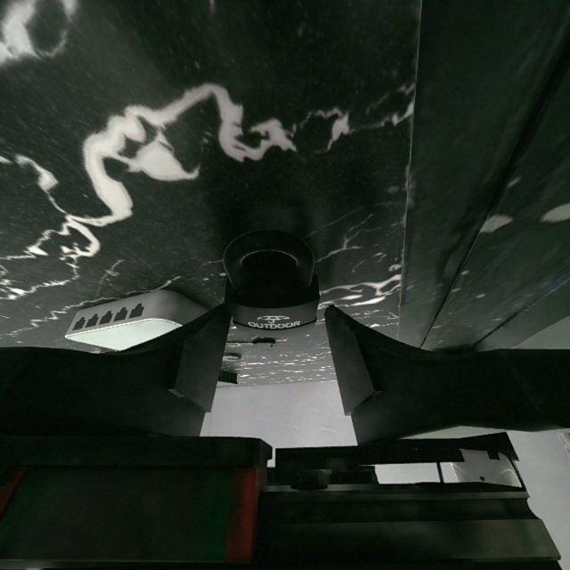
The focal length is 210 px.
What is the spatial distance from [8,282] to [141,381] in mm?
159

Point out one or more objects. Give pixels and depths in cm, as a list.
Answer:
- black padlock (276, 312): 11.5 cm

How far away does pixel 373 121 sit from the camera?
0.206ft

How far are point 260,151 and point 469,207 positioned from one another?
0.325ft

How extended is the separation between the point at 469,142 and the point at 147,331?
0.201m

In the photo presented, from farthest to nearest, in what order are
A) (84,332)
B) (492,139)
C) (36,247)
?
(84,332) > (36,247) > (492,139)

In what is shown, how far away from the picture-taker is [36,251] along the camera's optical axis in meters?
0.110

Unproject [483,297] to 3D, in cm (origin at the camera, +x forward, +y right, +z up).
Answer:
(17.6, 16.6, -1.1)

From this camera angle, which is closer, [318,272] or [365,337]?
[365,337]

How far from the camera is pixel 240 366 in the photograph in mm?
418

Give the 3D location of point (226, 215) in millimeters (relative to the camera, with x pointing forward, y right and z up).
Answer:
(92, -25, 31)

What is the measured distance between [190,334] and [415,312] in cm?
20.7

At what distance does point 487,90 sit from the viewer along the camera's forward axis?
2.44 inches

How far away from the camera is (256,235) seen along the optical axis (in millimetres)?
81

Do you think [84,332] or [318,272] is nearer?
[318,272]

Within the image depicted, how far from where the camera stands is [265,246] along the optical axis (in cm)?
8.2

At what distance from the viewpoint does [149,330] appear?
0.151 m

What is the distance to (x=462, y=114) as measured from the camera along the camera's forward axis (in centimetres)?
6.7
